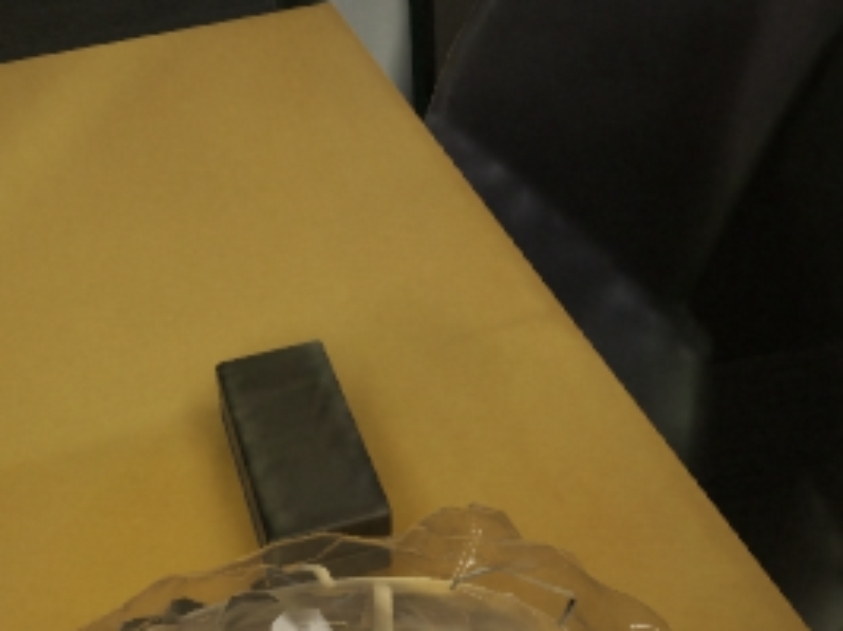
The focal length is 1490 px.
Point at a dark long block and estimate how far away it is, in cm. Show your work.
Location: (308, 413)
Edge pixels: (238, 468), (360, 432)
Span in pixels = √((360 − 238)² + (468 − 432)²) = 127 px
Actual span ≈ 5.4 cm
Depth = focal length × actual span ÷ span in pixels = 1490 × 5.4 ÷ 127 = 63.4 cm
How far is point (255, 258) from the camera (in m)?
0.81
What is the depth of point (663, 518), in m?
0.60
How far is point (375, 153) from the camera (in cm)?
89.3
